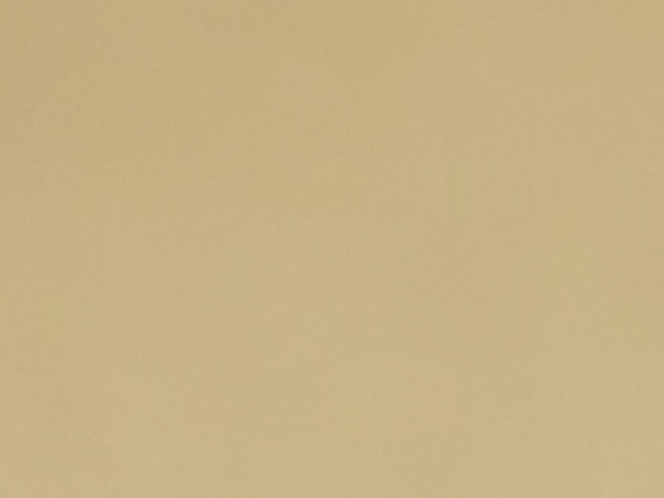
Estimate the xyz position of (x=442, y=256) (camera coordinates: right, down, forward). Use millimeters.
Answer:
(2, 0, 29)

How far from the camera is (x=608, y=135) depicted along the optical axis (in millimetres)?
28

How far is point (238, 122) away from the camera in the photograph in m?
0.028

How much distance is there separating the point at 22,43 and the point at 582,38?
0.010 metres

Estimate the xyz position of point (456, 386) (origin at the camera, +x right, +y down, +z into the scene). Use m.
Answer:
(0.003, 0.003, 0.031)

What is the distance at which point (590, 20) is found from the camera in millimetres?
27

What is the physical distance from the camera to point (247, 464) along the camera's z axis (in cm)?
3.2

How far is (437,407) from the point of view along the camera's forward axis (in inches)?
1.23

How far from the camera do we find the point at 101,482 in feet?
0.108

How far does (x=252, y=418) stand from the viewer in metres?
0.031

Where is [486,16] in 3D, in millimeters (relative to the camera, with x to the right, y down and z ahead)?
(3, -4, 26)

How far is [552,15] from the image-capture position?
0.087ft

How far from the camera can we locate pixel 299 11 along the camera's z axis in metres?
0.026
